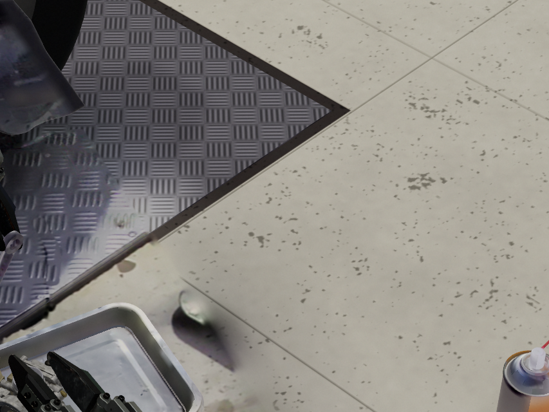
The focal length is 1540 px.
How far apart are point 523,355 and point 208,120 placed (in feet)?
2.375

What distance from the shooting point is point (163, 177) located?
6.920 ft

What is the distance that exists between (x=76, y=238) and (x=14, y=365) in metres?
0.825

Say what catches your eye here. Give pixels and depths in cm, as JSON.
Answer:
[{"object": "orange grey spray can", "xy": [526, 369], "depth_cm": 162.2}]

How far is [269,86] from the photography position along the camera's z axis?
2.269 meters

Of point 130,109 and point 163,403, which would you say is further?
point 130,109

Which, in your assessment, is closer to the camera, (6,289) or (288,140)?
(6,289)

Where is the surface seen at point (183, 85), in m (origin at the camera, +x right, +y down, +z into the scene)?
(-0.134, -0.177, 2.267)

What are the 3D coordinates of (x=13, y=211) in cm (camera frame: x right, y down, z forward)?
(-21.0, 0.4, 124.4)

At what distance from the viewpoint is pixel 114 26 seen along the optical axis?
2.375 m

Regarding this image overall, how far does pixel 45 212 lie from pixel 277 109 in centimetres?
38.5

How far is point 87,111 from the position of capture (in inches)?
87.22

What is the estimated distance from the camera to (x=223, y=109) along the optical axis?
7.305ft

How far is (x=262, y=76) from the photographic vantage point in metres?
2.287

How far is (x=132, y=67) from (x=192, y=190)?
11.53 inches

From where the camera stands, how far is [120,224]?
2.037m

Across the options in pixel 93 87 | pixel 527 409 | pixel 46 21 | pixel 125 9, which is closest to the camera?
pixel 527 409

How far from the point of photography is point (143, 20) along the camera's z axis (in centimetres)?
238.8
